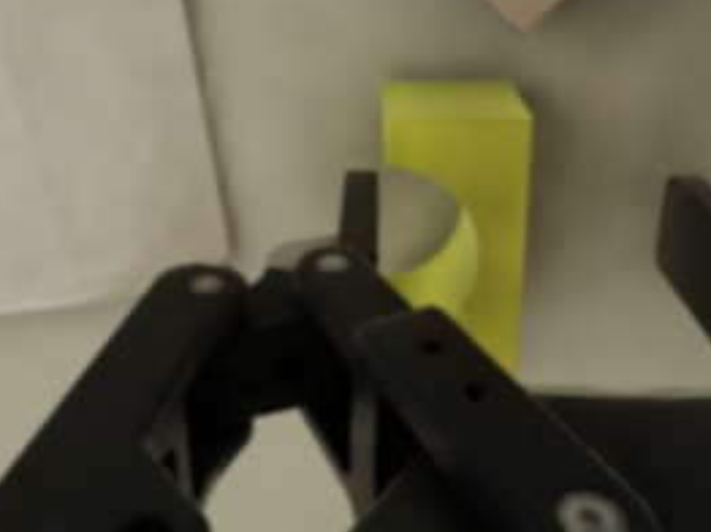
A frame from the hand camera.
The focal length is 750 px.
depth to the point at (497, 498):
7.4 cm
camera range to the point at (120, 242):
18.8 cm
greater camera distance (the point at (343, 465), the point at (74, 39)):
the point at (74, 39)
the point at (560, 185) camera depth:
18.1 cm
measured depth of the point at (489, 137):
14.5 cm
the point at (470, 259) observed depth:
16.6 cm
